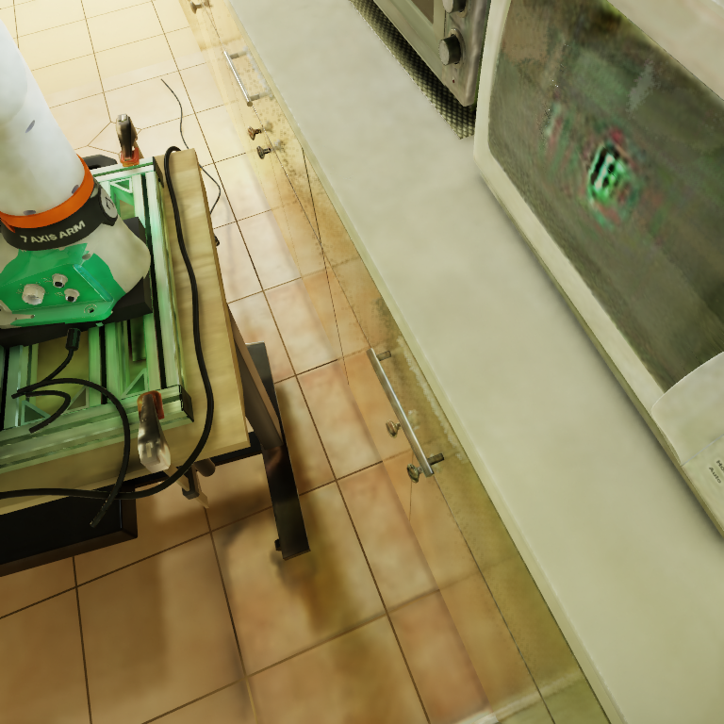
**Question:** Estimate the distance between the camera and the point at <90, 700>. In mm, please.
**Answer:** 1218

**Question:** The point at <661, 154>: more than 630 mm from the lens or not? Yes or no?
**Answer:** no

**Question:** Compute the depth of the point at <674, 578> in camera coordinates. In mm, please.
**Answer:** 427

